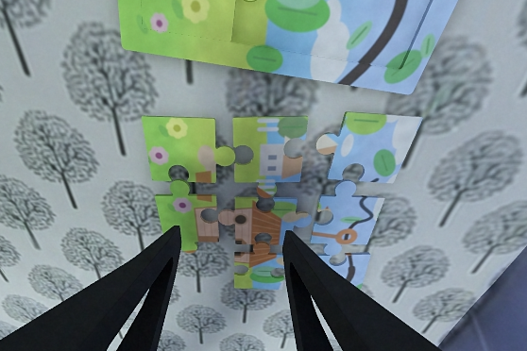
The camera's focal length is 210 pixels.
point 263,46 left or right of hand = Right.
forward gap from fingertips along the approach axis to point 263,46 = 3.8 centimetres.
Image-frame vertical shift to point the gripper at point 263,46 = Up.
Fingers up or down in cam image for point 263,118 = Up.
remaining TCP advance to point 263,118 = 3.7 centimetres.
L/R offset from the jaws to point 263,118 = Right: 1.7 centimetres.
